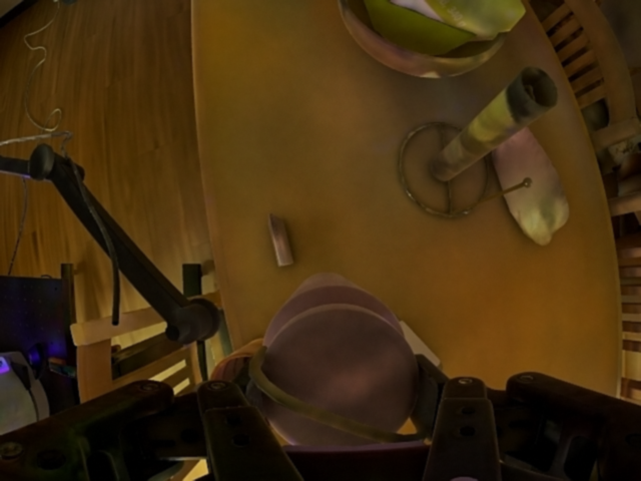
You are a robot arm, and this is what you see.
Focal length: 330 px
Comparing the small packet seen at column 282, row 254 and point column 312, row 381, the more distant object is the small packet seen at column 282, row 254.
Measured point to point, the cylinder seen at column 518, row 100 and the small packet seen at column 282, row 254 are 328 mm apart.
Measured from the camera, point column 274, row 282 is 494 mm away.
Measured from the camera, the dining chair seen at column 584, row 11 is 437 mm away.
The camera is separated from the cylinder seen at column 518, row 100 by 233 mm.
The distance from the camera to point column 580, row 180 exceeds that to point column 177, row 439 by 422 mm.
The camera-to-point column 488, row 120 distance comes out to 291 mm.
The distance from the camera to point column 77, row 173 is 277 mm.
